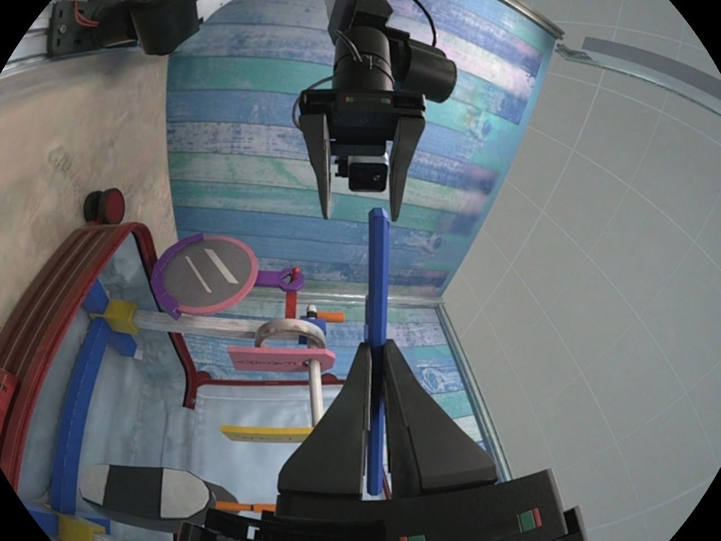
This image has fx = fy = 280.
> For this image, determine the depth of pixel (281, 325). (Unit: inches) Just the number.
12.4
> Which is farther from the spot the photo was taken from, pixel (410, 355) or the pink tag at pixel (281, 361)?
pixel (410, 355)
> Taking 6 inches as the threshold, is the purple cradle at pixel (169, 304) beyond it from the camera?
yes
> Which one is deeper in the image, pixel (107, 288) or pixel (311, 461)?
pixel (107, 288)
